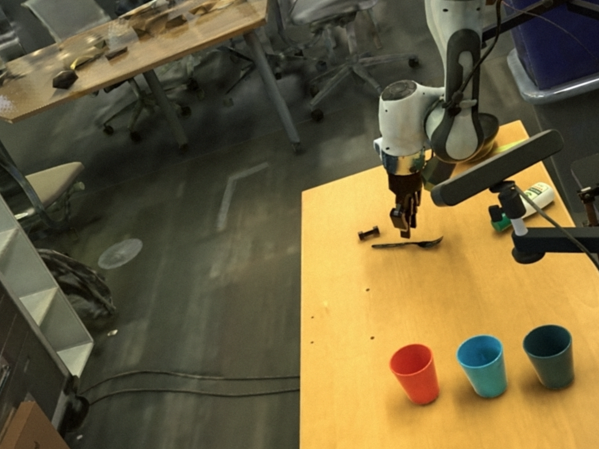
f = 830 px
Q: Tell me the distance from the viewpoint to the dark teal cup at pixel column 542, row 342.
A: 140 centimetres
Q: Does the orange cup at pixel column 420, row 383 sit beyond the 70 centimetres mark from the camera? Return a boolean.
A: true
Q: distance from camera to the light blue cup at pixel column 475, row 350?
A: 144 centimetres
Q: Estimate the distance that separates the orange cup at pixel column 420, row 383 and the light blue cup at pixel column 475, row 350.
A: 11 centimetres
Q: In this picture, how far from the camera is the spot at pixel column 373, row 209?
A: 206 centimetres
